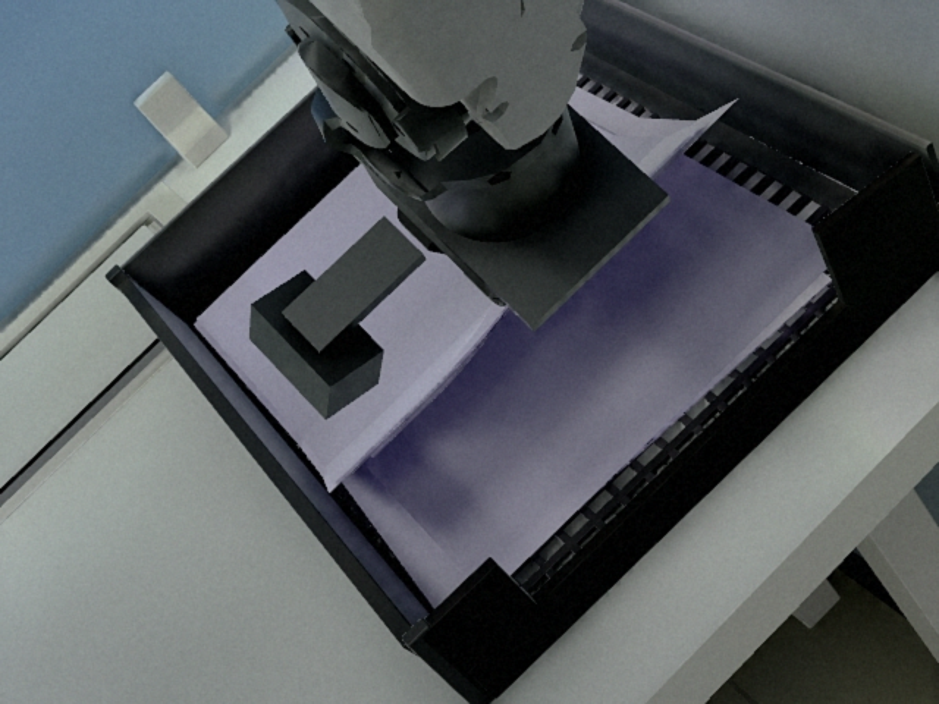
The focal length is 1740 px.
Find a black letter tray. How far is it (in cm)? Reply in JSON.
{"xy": [875, 236], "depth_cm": 67.5}
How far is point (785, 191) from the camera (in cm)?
77.5
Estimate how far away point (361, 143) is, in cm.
53.4
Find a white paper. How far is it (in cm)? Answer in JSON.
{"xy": [430, 574], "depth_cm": 74.1}
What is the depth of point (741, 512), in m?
0.68
